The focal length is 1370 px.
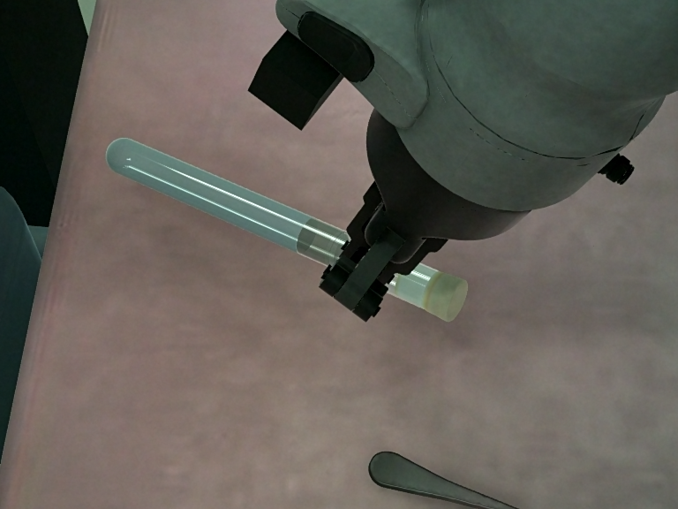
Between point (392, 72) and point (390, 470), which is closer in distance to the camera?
point (392, 72)

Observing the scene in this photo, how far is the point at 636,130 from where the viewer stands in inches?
17.93

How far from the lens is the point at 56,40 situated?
1.089m

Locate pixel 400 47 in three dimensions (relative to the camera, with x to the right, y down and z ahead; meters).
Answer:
(0.021, -0.070, 0.463)

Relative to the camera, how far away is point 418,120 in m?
0.475

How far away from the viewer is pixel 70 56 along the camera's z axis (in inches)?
44.24

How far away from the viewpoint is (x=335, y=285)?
0.551 m

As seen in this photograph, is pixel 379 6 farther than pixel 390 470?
No

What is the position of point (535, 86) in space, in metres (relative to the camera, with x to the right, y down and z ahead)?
(0.061, -0.052, 0.425)

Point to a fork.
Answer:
[417, 475]

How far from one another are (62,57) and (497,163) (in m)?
0.711

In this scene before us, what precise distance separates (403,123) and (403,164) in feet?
0.110

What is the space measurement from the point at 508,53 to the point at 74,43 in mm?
769

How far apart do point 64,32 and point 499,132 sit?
0.726 meters

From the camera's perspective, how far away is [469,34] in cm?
43.5

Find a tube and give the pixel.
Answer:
(235, 201)

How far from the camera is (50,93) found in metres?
1.085

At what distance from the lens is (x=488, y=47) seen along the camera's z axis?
1.406 ft
